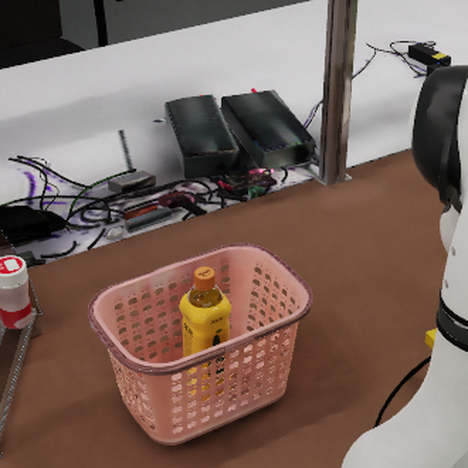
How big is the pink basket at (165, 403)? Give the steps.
Actual size ≈ 29.4 cm
Opposite edges: (116, 377), (311, 293)
Size in pixels = √((311 − 116)² + (377 − 293)²) = 212 px
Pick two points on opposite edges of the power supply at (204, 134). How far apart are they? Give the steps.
Actual size ≈ 11.7 cm
Opposite edges: (173, 145), (228, 127)
Size in pixels = √((228 − 173)² + (145 − 127)²) = 58 px
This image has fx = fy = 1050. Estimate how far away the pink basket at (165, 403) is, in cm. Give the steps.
Distance from the camera = focal length × actual size / size in pixels = 1050 × 29.4 / 212 = 145.6 cm
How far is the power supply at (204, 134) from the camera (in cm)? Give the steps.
Distance from the camera = focal length × actual size / size in pixels = 1050 × 11.7 / 58 = 211.8 cm
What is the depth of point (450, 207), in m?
1.232
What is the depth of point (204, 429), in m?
1.476
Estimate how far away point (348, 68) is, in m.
1.901
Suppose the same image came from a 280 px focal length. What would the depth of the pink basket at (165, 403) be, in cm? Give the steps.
Distance from the camera = focal length × actual size / size in pixels = 280 × 29.4 / 212 = 38.8 cm
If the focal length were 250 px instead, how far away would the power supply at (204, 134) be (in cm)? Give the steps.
Distance from the camera = focal length × actual size / size in pixels = 250 × 11.7 / 58 = 50.4 cm
